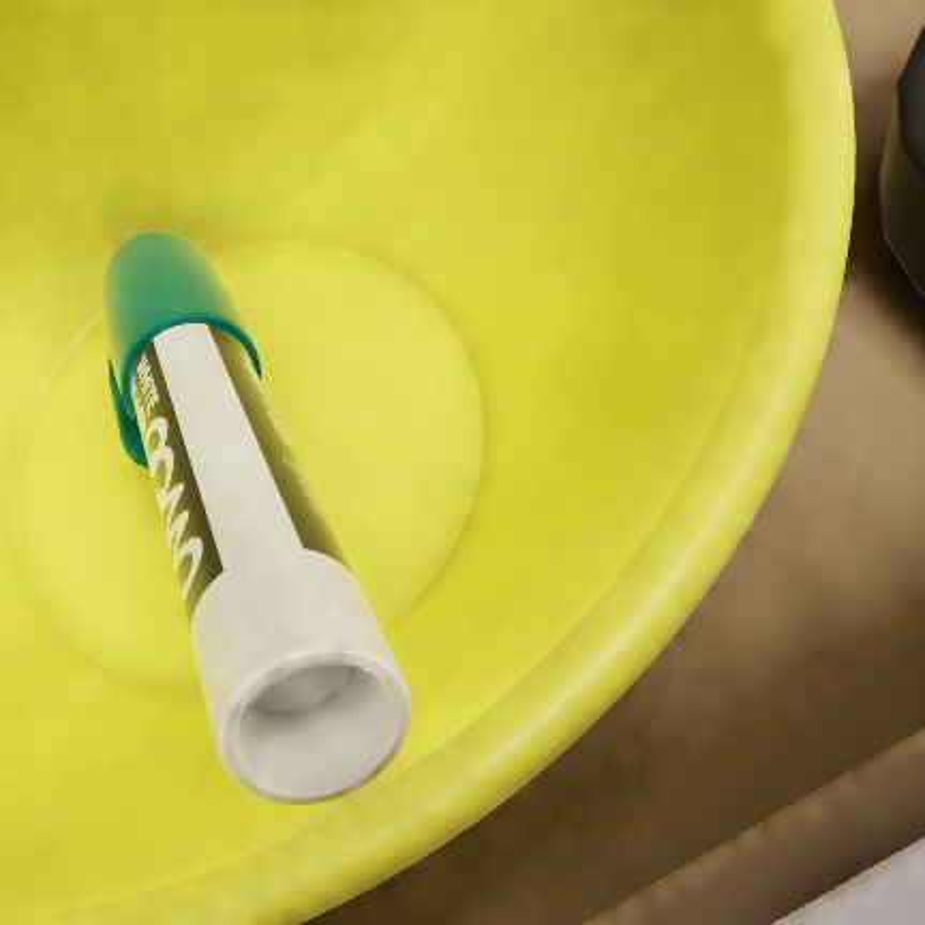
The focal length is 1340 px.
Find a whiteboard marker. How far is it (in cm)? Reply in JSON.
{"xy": [287, 632], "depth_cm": 11.8}
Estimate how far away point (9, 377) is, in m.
0.225
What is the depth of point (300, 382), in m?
0.214
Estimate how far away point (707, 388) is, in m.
0.133
